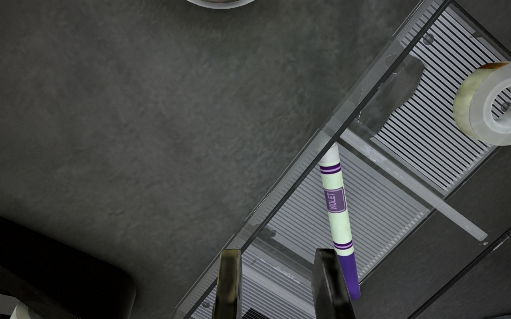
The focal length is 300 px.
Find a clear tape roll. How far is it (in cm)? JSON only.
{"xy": [478, 90], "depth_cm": 18.8}
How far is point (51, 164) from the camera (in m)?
0.233
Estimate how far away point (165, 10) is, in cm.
19.7
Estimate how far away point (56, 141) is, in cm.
22.6
